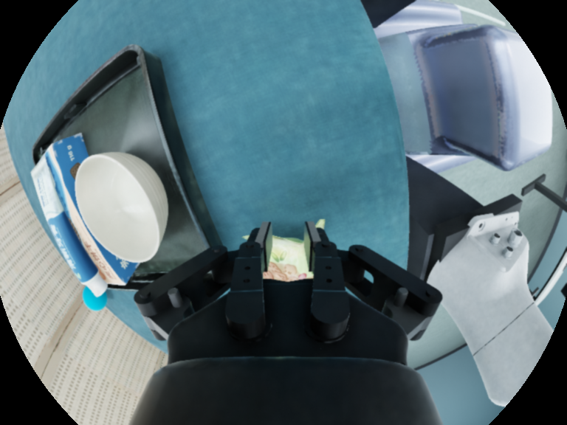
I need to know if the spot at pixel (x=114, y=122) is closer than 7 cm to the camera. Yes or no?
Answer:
no
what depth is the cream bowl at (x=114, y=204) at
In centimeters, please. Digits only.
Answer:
18.5
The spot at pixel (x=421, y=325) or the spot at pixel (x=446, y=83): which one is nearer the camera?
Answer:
spot at pixel (x=421, y=325)
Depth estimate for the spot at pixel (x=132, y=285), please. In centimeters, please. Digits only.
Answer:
25.2
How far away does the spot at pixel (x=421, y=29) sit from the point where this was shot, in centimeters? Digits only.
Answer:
18.6
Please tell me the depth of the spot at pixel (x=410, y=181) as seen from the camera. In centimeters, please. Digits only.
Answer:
36.1
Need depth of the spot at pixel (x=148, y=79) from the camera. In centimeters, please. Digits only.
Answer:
11.1
